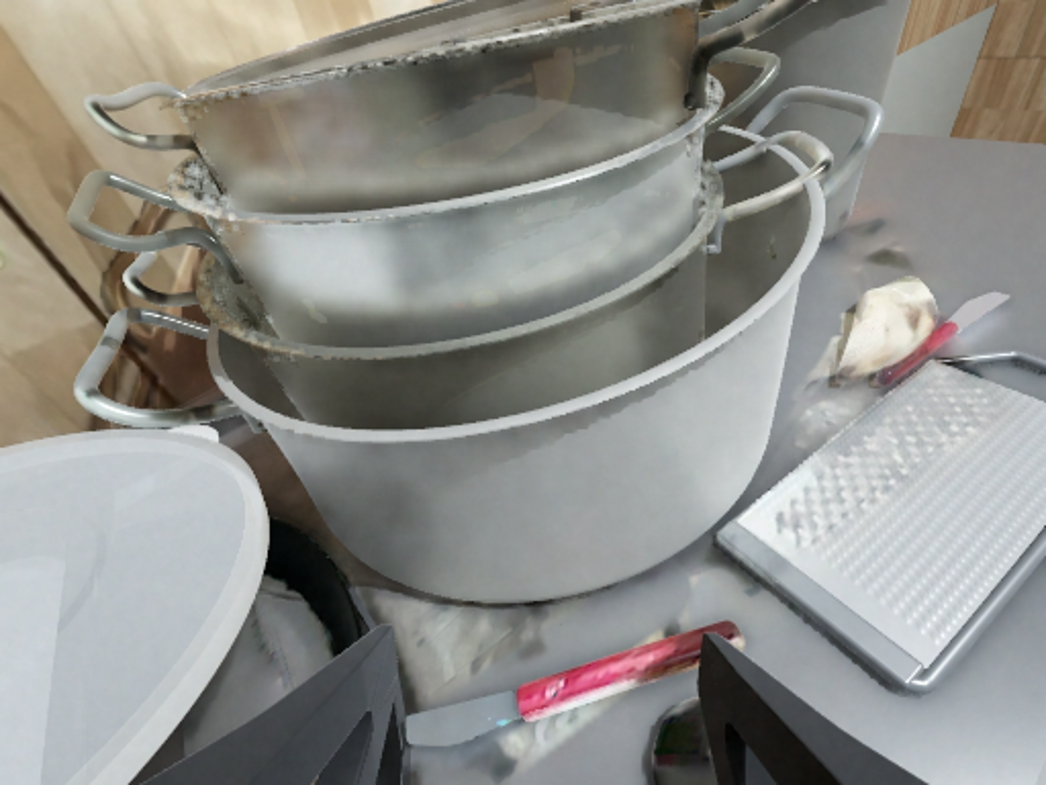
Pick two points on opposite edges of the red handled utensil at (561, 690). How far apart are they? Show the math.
Actual size ≈ 17.1 cm
Edges: (406, 738), (743, 636)
Size in pixels = √((743 − 406)² + (738 − 636)²) = 352 px
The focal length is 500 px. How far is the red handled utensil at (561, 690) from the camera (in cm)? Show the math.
Distance from the camera = focal length × actual size / size in pixels = 500 × 17.1 / 352 = 24.3 cm
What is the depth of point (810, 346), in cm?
41.7
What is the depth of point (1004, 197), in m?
0.549
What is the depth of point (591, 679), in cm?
24.1
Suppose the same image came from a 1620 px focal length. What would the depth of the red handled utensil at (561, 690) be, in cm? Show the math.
Distance from the camera = focal length × actual size / size in pixels = 1620 × 17.1 / 352 = 78.7 cm
